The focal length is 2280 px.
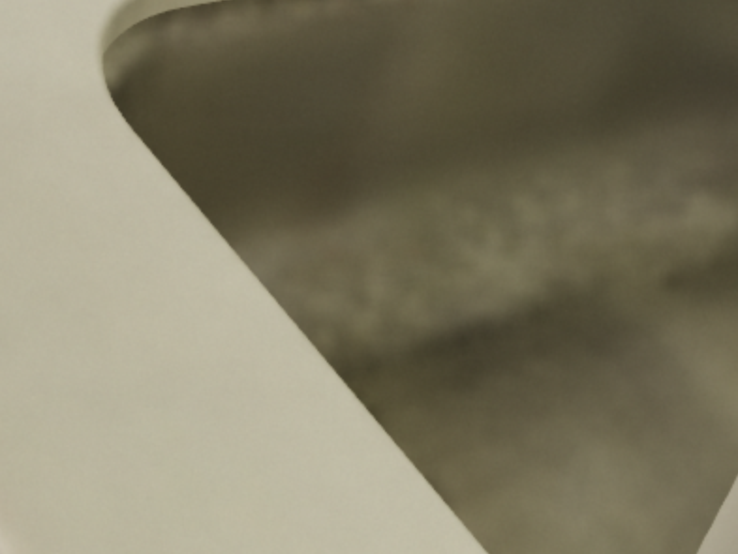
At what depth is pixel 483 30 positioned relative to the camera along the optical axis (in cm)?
73.6

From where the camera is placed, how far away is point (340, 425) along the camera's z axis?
0.525 meters

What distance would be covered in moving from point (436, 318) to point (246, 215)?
91 millimetres

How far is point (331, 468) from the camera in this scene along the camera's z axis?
515 mm

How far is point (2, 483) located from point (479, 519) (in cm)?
26.8

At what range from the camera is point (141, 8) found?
2.078 ft

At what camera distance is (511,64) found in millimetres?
760

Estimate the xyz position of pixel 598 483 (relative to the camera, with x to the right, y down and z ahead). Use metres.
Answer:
(0.076, 0.068, 0.753)

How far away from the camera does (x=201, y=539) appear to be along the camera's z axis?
0.488 metres

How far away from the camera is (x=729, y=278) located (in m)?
0.854

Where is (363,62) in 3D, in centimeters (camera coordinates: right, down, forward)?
(-0.2, -6.6, 70.8)

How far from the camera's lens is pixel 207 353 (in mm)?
530

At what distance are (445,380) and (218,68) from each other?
15.4 cm

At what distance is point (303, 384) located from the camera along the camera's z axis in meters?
0.532

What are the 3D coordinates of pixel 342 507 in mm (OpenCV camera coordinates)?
(-6, 51, 507)
